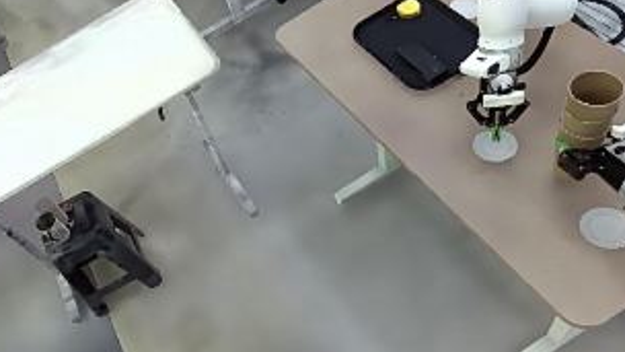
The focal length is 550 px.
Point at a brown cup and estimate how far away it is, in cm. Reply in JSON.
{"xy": [603, 95], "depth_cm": 104.0}
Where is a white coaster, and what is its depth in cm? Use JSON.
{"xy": [617, 233], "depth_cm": 111.9}
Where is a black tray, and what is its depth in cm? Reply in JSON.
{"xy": [455, 31], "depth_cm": 152.7}
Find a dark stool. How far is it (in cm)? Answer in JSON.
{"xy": [83, 245], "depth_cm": 210.3}
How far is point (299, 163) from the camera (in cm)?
256.8
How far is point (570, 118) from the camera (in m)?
1.032
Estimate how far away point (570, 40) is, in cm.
140.8
